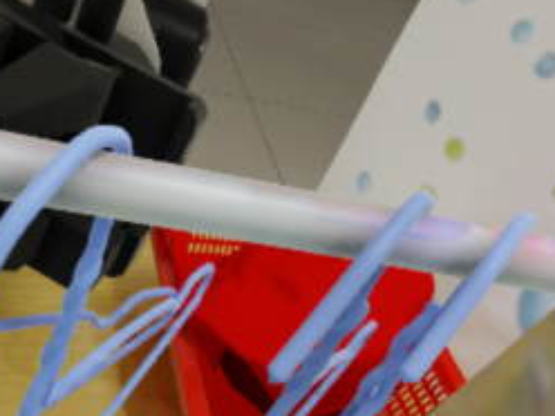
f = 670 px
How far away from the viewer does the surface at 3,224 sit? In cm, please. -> Around 10.4 centimeters.
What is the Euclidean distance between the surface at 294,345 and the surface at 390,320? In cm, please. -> Around 44.0 centimeters.
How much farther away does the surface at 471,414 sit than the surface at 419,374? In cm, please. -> Around 8.3 centimeters.
